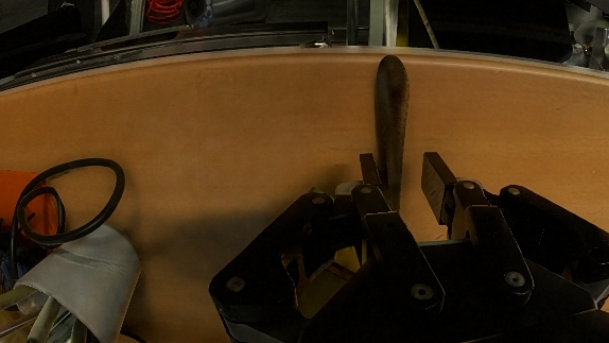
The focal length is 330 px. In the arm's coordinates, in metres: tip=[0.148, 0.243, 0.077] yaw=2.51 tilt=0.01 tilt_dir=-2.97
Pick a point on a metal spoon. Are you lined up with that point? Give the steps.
Metal spoon: at (396, 99)
Spot straight below the gripper: (393, 161)
Offset right in the image ≈ 0.001 m
Offset up in the image ≈ 0.033 m
Image right, in the arm's axes = (cos(yaw), sin(yaw)) = (cos(2.51), sin(2.51)) = (-0.807, 0.590)
Image up, in the arm's axes = (-sin(yaw), cos(yaw)) = (-0.590, -0.807)
Move = offset right × image right + offset up × image up = 0.001 × (-0.807, 0.590) + 0.033 × (-0.590, -0.807) = (-0.020, -0.026) m
Target = tip + move = (0.148, 0.243) + (-0.020, -0.026) = (0.128, 0.217) m
Length of the move = √((-0.020)² + (-0.026)²) = 0.033 m
Lined up (within 0.02 m)? 0.033 ≥ 0.02, so no
